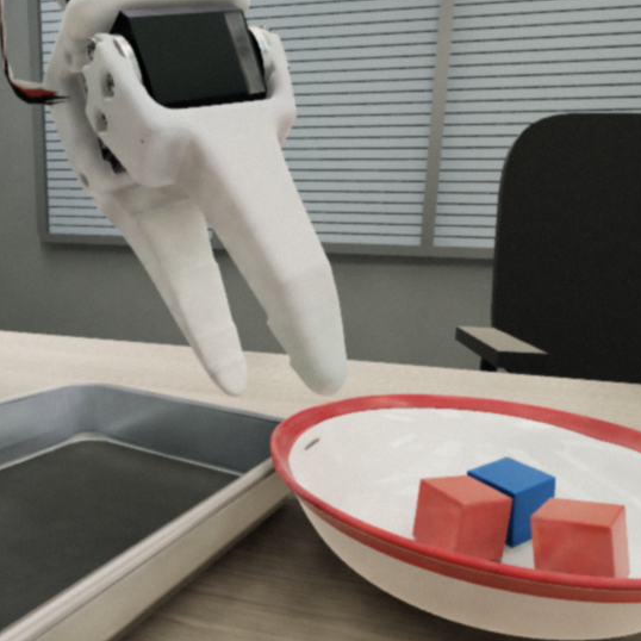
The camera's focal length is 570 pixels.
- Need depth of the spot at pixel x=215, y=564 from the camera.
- 174 millimetres.
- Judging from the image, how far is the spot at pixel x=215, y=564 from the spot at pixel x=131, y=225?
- Around 108 millimetres, point to point.
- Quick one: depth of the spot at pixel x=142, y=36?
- I'd say 124 millimetres.
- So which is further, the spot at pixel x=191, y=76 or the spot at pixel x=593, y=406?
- The spot at pixel x=593, y=406 is farther.
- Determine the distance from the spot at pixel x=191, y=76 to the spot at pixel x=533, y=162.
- 1213 millimetres or so.
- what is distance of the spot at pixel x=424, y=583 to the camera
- Looks like 132 millimetres.
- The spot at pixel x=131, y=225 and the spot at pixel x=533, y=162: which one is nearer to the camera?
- The spot at pixel x=131, y=225, by the look of it.
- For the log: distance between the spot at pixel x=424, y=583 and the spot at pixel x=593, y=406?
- I get 309 millimetres.
